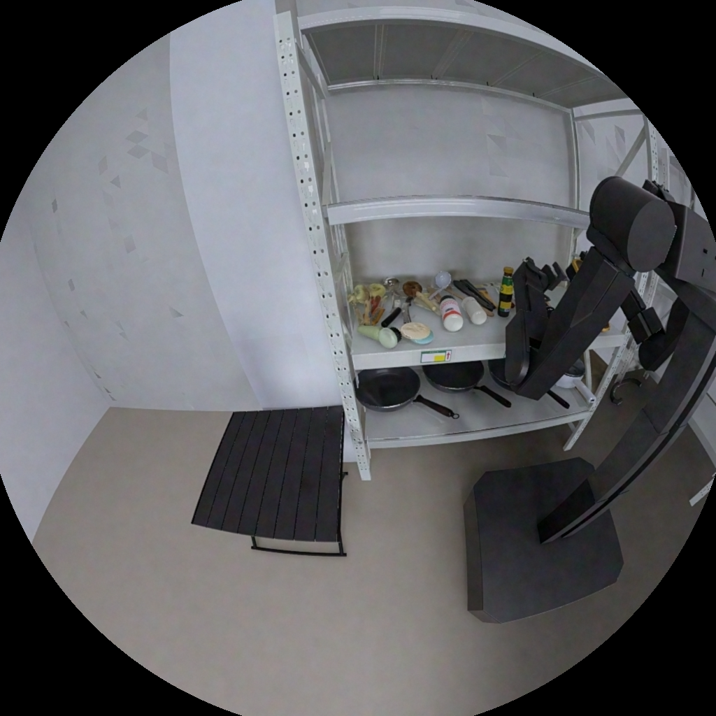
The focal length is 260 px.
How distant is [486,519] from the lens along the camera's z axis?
2.357 feet

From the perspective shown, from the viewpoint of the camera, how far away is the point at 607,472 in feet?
1.195

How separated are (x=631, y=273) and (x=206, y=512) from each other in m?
1.207

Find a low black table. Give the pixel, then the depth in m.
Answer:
(263, 456), 0.857 m

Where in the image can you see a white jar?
[449, 321]

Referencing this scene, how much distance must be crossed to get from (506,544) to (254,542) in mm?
1043

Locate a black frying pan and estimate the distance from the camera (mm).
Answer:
(466,375), 1229 mm

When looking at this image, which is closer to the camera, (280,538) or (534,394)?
(534,394)

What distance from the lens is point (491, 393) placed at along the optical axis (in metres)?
0.988

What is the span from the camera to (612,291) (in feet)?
0.796

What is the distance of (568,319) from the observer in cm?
32.4

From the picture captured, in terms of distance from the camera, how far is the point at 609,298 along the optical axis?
9.95 inches

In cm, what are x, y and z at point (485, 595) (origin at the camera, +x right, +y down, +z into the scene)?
(39.7, 73.9, 49.3)

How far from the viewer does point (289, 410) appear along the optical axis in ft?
3.425

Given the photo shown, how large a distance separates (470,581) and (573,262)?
1.232 m

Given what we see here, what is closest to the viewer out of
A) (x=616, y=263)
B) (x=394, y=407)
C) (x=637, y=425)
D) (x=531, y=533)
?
(x=616, y=263)

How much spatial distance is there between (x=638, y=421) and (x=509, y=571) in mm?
621

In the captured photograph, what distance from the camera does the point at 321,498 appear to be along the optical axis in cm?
70.6

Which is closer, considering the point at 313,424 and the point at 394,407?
the point at 313,424

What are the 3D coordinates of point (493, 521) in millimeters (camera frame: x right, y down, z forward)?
(479, 580, 702)
